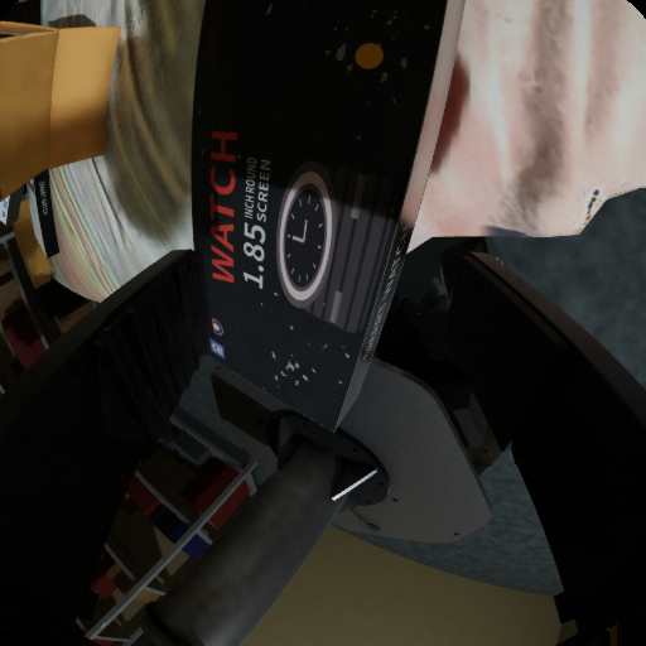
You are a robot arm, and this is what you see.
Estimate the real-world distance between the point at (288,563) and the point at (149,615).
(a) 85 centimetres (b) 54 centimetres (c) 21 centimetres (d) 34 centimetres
c
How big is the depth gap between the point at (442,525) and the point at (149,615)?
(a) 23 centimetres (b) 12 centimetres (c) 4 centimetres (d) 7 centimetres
a
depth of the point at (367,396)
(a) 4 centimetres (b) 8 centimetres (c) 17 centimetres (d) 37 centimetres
d
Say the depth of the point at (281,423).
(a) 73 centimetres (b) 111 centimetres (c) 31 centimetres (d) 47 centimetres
d
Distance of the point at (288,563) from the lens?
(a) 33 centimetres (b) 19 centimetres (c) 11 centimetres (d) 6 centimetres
a
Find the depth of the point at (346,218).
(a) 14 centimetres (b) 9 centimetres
b
